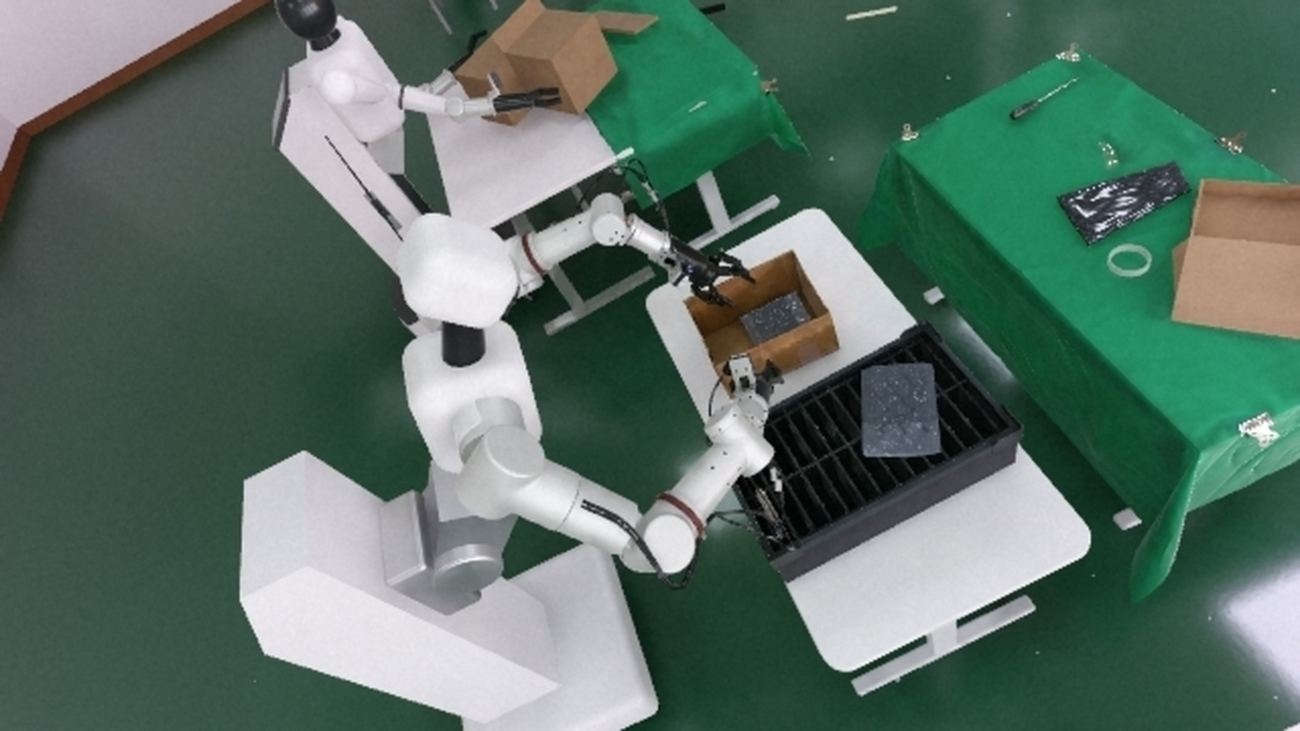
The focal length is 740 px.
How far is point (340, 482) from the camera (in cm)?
153.5
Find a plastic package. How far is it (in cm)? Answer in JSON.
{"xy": [888, 399], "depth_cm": 158.0}
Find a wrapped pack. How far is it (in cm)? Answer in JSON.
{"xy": [1160, 183], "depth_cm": 184.4}
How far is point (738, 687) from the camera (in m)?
2.215
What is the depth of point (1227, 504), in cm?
206.1
